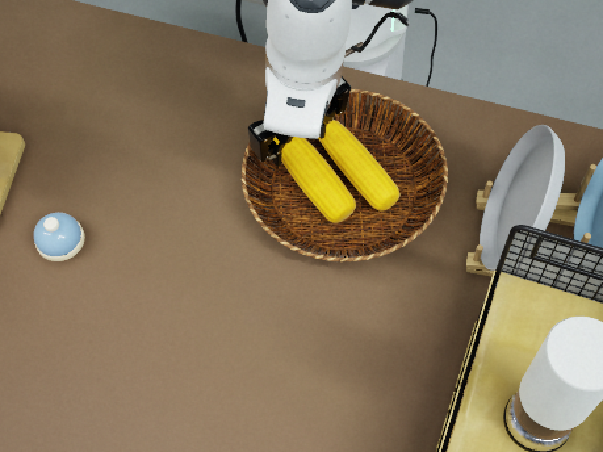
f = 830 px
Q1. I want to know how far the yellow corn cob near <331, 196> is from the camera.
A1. About 43.1 inches.

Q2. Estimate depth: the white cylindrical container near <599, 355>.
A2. I'd say 26.5 inches.

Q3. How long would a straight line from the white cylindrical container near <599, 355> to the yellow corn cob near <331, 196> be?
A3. Roughly 19.2 inches.

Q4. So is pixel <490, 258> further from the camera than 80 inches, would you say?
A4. no

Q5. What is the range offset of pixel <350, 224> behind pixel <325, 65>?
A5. Something like 9.5 inches.

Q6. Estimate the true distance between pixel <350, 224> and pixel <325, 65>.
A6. ~11.7 inches

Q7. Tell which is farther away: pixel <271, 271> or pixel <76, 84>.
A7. The more distant is pixel <76, 84>.

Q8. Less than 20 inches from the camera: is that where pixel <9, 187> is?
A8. no

